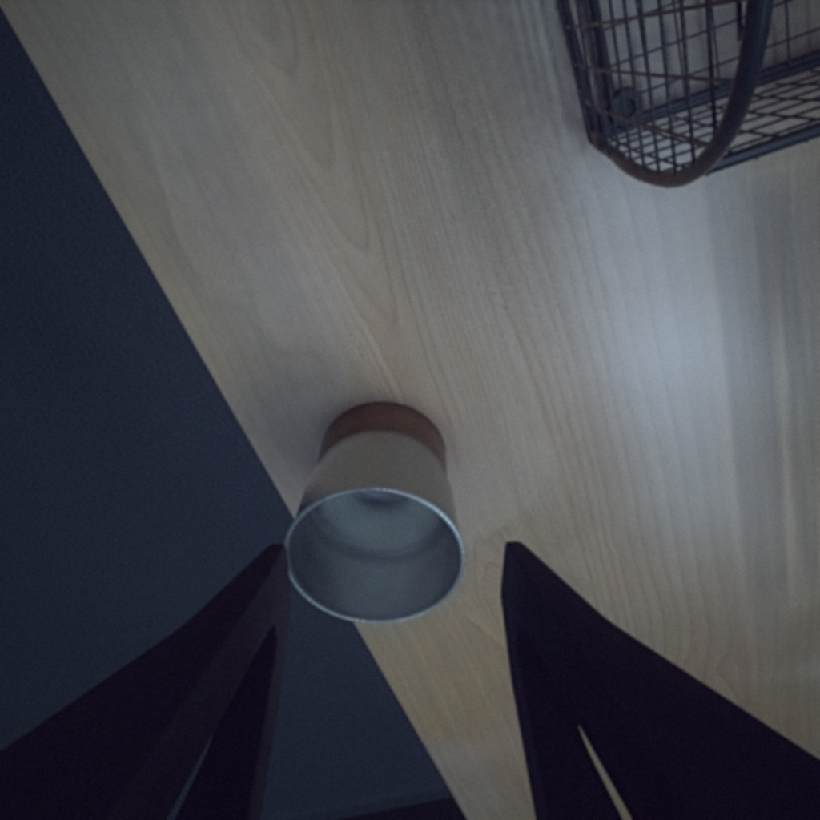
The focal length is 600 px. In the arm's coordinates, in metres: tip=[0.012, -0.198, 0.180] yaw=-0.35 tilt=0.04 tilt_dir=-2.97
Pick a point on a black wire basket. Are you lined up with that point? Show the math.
Black wire basket: pixel (631, 102)
Where the gripper would land: (408, 278)
Offset right in the picture ~ 0.088 m
Offset up in the picture ~ 0.075 m
Picture right, in the arm's axes = (cos(yaw), sin(yaw)) = (cos(-0.35), sin(-0.35)) = (0.939, -0.343)
Picture up, in the arm's axes = (-sin(yaw), cos(yaw)) = (0.343, 0.939)
Move = offset right * picture right + offset up * picture up = 0.088 * (0.939, -0.343) + 0.075 * (0.343, 0.939) = (0.108, 0.040) m
New position = tip + move = (0.012, -0.198) + (0.108, 0.040) = (0.120, -0.158) m
Distance to move = sqrt(0.108**2 + 0.040**2) = 0.115 m
Lined up (within 0.02 m)? 0.115 >= 0.02, so no
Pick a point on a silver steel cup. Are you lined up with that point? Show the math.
Silver steel cup: pixel (350, 548)
Where the gripper would land: (408, 278)
Offset right in the picture ~ -0.029 m
Offset up in the picture ~ -0.131 m
Picture right, in the arm's axes = (cos(yaw), sin(yaw)) = (cos(-0.35), sin(-0.35)) = (0.939, -0.343)
Picture up, in the arm's axes = (-sin(yaw), cos(yaw)) = (0.343, 0.939)
Move = offset right * picture right + offset up * picture up = -0.029 * (0.939, -0.343) + (-0.131) * (0.343, 0.939) = (-0.072, -0.113) m
New position = tip + move = (0.012, -0.198) + (-0.072, -0.113) = (-0.060, -0.311) m
Distance to move = sqrt((-0.072)**2 + (-0.113)**2) = 0.134 m
Lined up (within 0.02 m)? 0.134 >= 0.02, so no
